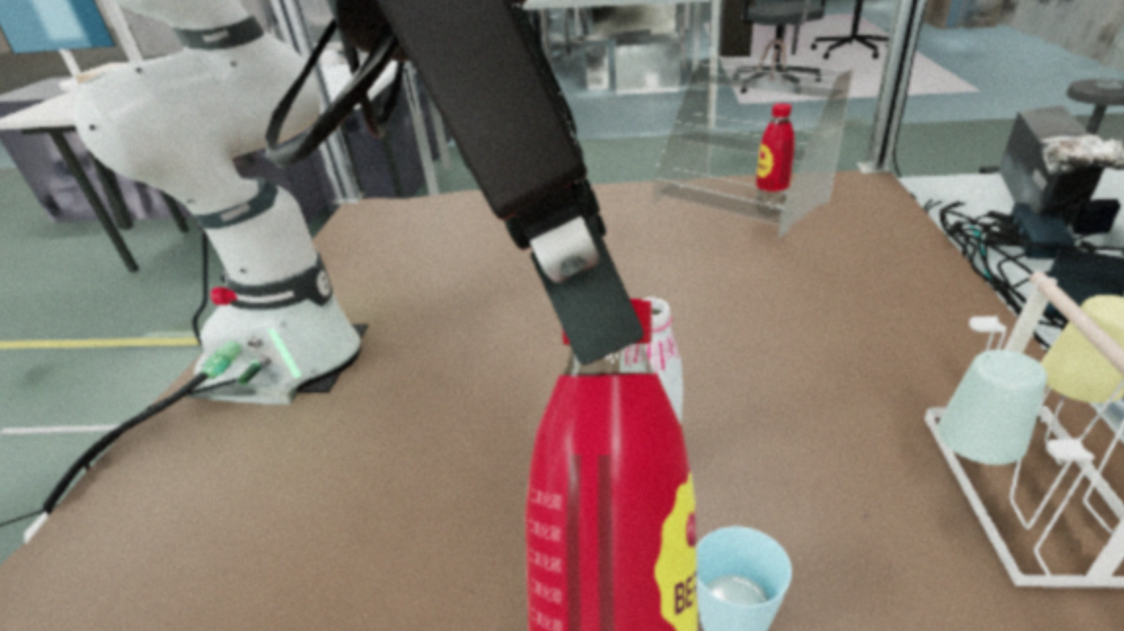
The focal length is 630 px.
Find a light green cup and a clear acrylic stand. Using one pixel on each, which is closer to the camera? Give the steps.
Light green cup: pixel (992, 419), depth ≈ 55.9 cm
Clear acrylic stand: pixel (687, 143), depth ≈ 127.8 cm
Comparison: 55.9 < 127.8
Closer: light green cup
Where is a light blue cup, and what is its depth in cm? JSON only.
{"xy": [735, 612], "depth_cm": 48.2}
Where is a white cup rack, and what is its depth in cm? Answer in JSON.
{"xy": [1044, 290], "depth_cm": 61.0}
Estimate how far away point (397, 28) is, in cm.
14.4
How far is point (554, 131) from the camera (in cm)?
15.8
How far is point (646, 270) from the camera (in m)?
1.06
